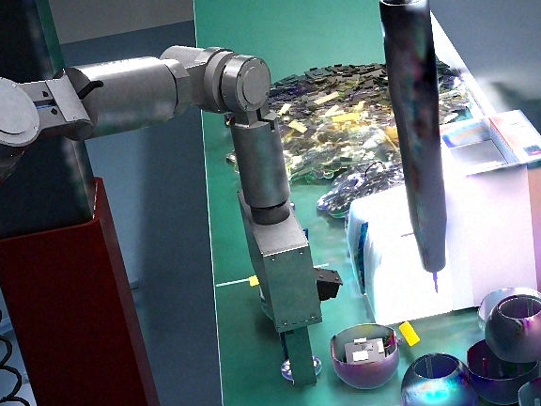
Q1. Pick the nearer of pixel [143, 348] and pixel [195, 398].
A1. pixel [143, 348]

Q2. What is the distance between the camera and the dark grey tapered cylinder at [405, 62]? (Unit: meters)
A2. 1.13

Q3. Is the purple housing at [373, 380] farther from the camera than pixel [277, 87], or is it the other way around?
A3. pixel [277, 87]

